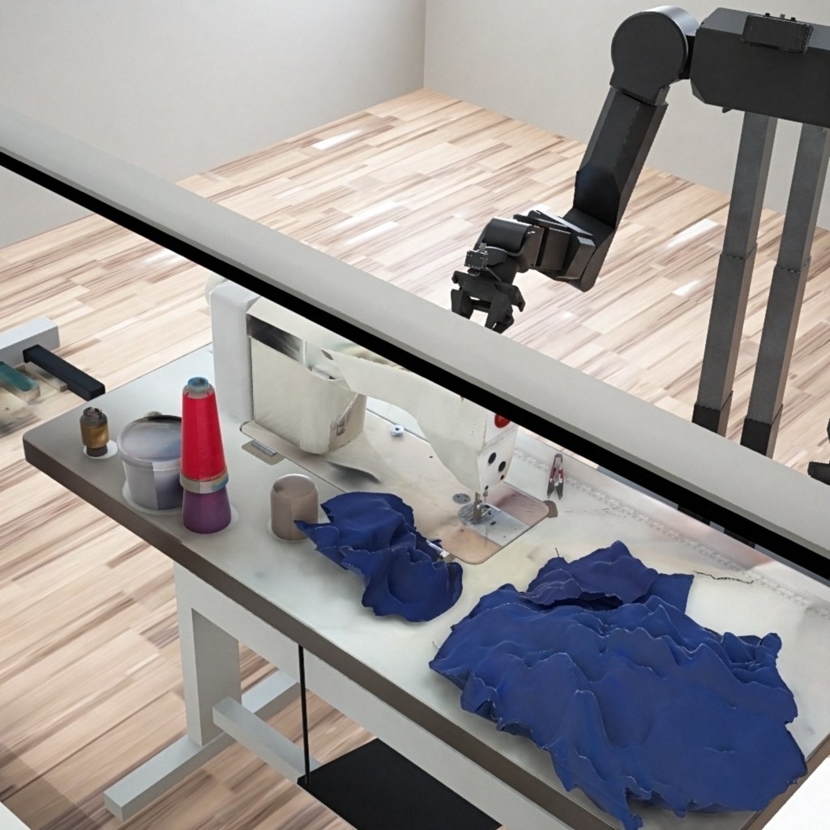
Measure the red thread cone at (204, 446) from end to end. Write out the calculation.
Actual span ≈ 16.3 cm
Edge pixels: (204, 377), (204, 493)
Apparent span = 493 − 377 = 116 px
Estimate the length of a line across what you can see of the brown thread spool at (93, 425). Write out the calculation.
Actual span ≈ 7.5 cm
Edge pixels: (92, 407), (97, 456)
Apparent span = √((97 − 92)² + (456 − 407)²) = 49 px
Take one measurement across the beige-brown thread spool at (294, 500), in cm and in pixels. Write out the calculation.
Actual span ≈ 9.1 cm
Edge pixels: (294, 474), (294, 541)
Apparent span = 541 − 474 = 67 px
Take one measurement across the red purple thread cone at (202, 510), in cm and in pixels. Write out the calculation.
Actual span ≈ 6.6 cm
Edge pixels: (182, 512), (230, 508)
Apparent span = √((230 − 182)² + (512 − 508)²) = 48 px
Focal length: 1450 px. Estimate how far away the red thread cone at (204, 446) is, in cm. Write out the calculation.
Depth = focal length × actual span / apparent span = 1450 × 16.3 / 116 = 203.8 cm
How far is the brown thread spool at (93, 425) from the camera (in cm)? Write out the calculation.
Depth = focal length × actual span / apparent span = 1450 × 7.5 / 49 = 221.9 cm
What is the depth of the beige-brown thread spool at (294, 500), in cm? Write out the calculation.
Depth = focal length × actual span / apparent span = 1450 × 9.1 / 67 = 196.9 cm
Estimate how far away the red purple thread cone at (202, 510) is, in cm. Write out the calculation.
Depth = focal length × actual span / apparent span = 1450 × 6.6 / 48 = 199.4 cm
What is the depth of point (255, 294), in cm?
214.2
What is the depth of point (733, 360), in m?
2.61
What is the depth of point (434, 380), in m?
1.40
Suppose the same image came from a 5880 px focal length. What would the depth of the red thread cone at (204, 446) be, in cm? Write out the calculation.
Depth = focal length × actual span / apparent span = 5880 × 16.3 / 116 = 826.2 cm
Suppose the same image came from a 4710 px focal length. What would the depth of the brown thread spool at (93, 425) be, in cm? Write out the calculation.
Depth = focal length × actual span / apparent span = 4710 × 7.5 / 49 = 720.9 cm
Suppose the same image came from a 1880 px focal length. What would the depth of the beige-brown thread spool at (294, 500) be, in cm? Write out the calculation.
Depth = focal length × actual span / apparent span = 1880 × 9.1 / 67 = 255.3 cm
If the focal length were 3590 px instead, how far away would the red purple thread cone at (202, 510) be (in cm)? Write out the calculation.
Depth = focal length × actual span / apparent span = 3590 × 6.6 / 48 = 493.6 cm
